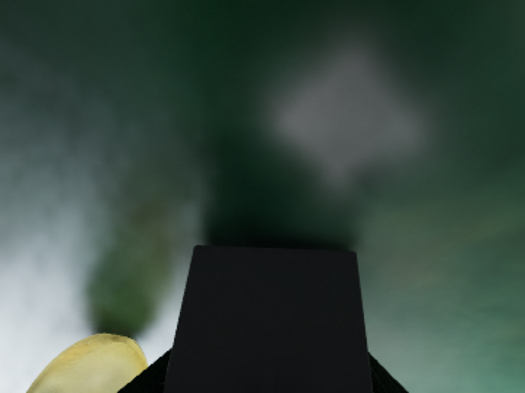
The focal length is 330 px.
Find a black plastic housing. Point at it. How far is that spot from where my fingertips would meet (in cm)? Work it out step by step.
Where the fingertips would meet: at (271, 353), depth ≈ 9.4 cm
Black plastic housing: at (229, 376), depth ≈ 6.4 cm
Forward = object depth − fingertip depth = 6.4 − 9.4 = -3.0 cm
Right of the fingertips ≈ -0.7 cm
Down from the fingertips ≈ -0.7 cm
Total distance = √(forward² + right² + down²) = √((-3.0)² + (-0.7)² + (-0.7)²) = 3.2 cm
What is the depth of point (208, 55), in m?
0.05
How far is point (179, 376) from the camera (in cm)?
6.3
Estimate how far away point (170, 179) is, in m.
0.07
